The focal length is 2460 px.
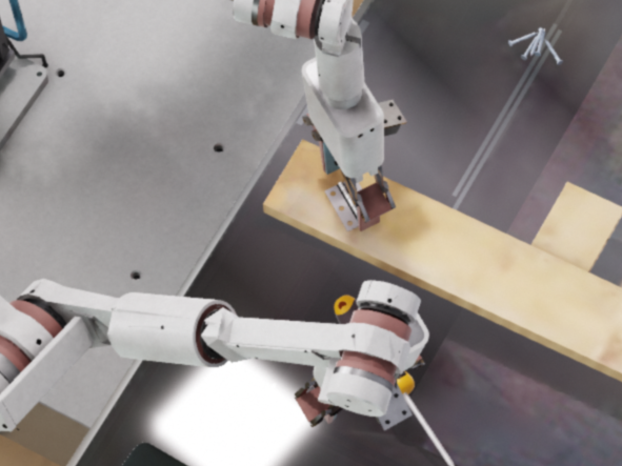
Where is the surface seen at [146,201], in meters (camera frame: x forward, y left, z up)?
(2.859, 0.190, 0.037)

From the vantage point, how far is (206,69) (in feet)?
9.630

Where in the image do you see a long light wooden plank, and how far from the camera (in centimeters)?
(504, 288), 228.7 centimeters

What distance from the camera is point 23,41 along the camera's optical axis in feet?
9.728

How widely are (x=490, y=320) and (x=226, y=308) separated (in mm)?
420

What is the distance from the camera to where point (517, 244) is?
230.7 cm

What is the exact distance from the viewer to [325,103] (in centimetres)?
214.6

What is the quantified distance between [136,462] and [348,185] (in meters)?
0.314

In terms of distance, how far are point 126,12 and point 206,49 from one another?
113mm

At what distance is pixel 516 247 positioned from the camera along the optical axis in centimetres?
230.6

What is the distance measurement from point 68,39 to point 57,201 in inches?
8.65

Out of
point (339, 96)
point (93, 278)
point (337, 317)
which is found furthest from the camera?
point (93, 278)

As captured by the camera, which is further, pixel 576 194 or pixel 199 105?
pixel 199 105

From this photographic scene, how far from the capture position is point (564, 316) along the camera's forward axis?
7.452 feet

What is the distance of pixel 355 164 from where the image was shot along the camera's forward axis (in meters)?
2.178

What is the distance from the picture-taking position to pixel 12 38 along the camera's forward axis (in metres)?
2.912

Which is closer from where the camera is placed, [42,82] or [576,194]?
[576,194]

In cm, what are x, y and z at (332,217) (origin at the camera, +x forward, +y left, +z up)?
(233.0, -2.0, 1.5)
